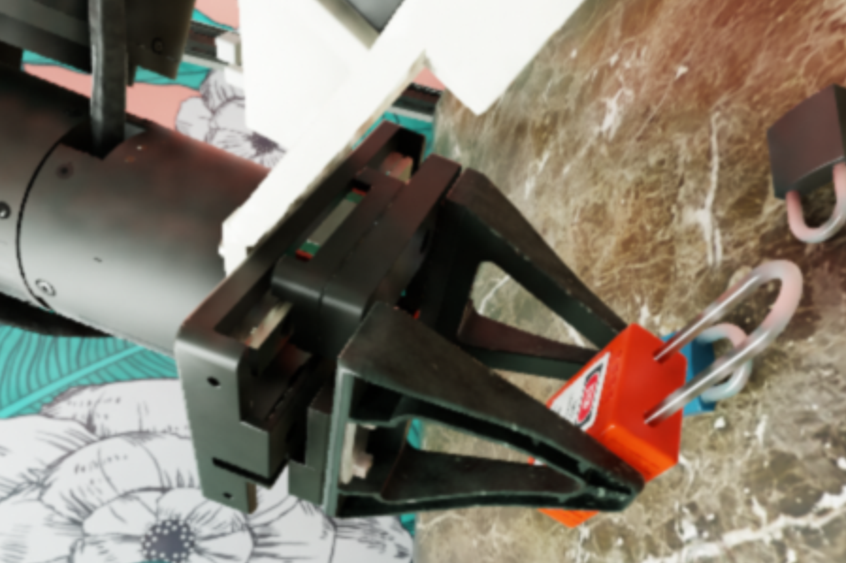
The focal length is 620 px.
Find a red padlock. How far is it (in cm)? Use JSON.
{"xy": [622, 405], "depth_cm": 14.8}
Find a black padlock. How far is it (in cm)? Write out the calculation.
Pixel: (824, 117)
Edge pixels: (807, 98), (825, 240)
Span in pixels = √((825 - 807)² + (240 - 98)²) = 143 px
Actual span ≈ 5.1 cm
Depth = focal length × actual span / span in pixels = 620 × 5.1 / 143 = 22.1 cm
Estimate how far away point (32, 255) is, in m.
0.142
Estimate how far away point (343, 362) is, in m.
0.118
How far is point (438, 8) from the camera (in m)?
0.094
